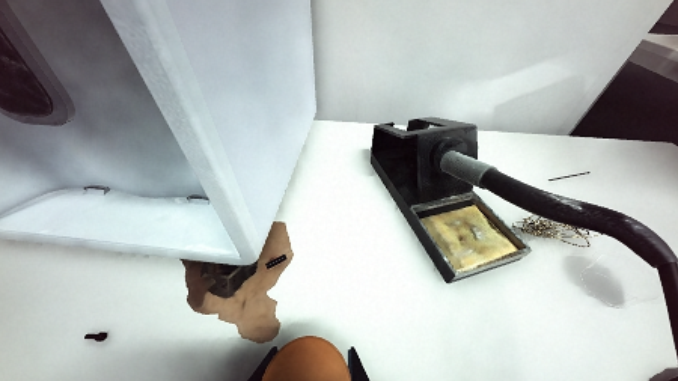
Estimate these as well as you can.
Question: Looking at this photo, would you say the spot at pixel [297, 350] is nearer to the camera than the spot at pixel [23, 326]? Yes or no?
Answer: Yes

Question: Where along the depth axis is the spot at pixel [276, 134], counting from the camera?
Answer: 180 millimeters

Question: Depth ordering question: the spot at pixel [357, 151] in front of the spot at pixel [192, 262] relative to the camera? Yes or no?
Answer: No

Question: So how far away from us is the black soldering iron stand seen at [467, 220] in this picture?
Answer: 203 millimeters

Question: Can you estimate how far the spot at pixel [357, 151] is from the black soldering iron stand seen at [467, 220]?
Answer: 150 millimeters

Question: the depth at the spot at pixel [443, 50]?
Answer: 269 millimeters

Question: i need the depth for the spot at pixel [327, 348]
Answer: 94 millimeters

